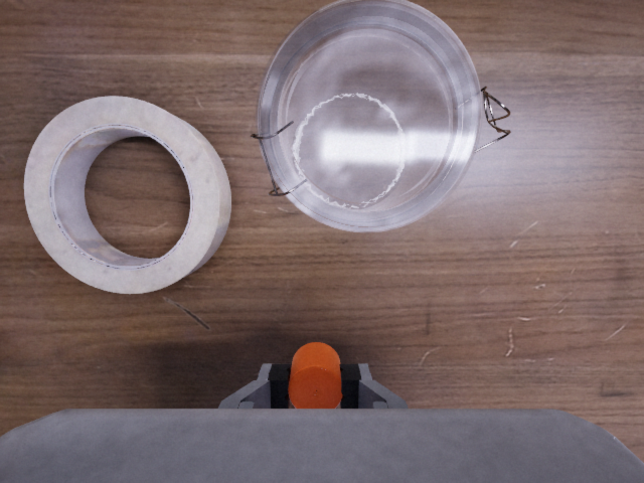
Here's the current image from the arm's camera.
- what is distance of the orange end cap near (x=311, y=387) to the camera
I need it in mm. Reply in plain English.
- The orange end cap near (x=311, y=387) has a depth from the camera of 150 mm.
- Distance between the spot at pixel (x=353, y=243) and the orange end cap near (x=311, y=387) please
I need it in mm. Reply in plain English.
- The straight-line distance between the spot at pixel (x=353, y=243) and the orange end cap near (x=311, y=387) is 95 mm.
- Is it more than 100 mm from the camera to the spot at pixel (x=520, y=168)? Return a boolean.
- true
- Taking the clear jar near (x=405, y=130) as the closer one, how much farther is the spot at pixel (x=600, y=11)? I need it in mm. Reply in plain English.
- Along the optical axis, the spot at pixel (x=600, y=11) is offset behind the clear jar near (x=405, y=130) by 76 mm.
- Find the real distance, not the image one, between the clear jar near (x=405, y=130) and the spot at pixel (x=600, y=11). I need it in mm. Reply in plain English.
- From the clear jar near (x=405, y=130) to the spot at pixel (x=600, y=11) it is 185 mm.
- What is the distance between the spot at pixel (x=191, y=308) and the cream tape roll near (x=66, y=207), measured point to point? I need it in mm. Reply in plain English.
- Straight-line distance, the spot at pixel (x=191, y=308) to the cream tape roll near (x=66, y=207): 97 mm.
